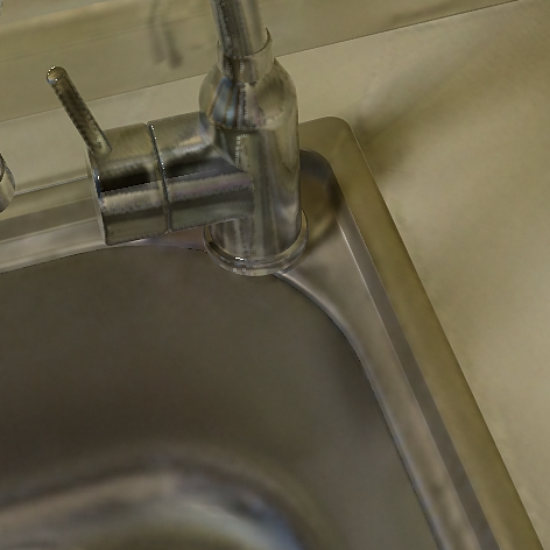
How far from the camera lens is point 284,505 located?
3.424 ft

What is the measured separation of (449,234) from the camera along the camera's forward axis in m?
0.93

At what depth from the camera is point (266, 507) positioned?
104.9cm

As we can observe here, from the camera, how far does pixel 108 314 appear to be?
97.8cm

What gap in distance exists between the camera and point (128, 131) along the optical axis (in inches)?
34.69

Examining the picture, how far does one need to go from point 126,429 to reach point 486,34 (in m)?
0.26

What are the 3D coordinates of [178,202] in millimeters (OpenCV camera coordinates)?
(-40, -31, 875)

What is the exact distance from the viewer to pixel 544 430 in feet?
2.83

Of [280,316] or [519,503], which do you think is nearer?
[519,503]

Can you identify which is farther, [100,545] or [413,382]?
[100,545]

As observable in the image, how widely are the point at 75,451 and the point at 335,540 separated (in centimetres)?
13.8

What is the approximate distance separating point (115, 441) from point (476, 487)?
10.31 inches

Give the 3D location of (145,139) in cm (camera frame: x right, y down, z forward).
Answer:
(-5.5, -5.7, 87.6)

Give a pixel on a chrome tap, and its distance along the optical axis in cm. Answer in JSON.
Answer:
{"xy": [223, 154], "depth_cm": 87.2}

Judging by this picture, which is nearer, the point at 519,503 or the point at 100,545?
the point at 519,503

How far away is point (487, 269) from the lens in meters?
0.92

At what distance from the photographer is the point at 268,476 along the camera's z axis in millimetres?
1045

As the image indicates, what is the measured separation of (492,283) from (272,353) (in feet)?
0.39
